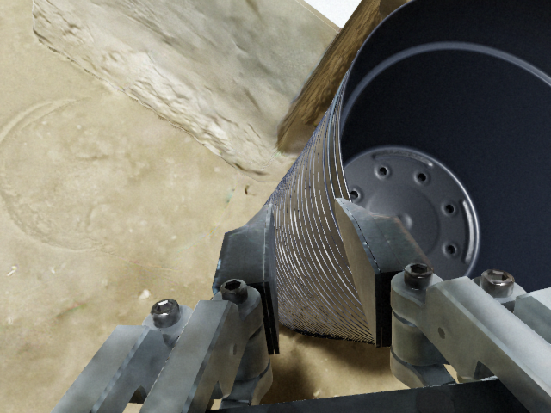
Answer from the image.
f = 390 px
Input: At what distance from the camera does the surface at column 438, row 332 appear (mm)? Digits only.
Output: 65
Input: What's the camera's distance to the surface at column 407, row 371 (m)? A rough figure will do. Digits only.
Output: 0.08
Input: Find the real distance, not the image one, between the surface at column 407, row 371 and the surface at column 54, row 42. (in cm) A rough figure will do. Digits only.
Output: 76
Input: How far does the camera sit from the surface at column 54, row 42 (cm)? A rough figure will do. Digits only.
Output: 65
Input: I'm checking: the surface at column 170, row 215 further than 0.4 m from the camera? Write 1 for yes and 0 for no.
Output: 1
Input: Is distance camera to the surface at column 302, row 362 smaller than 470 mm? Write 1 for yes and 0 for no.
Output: 0
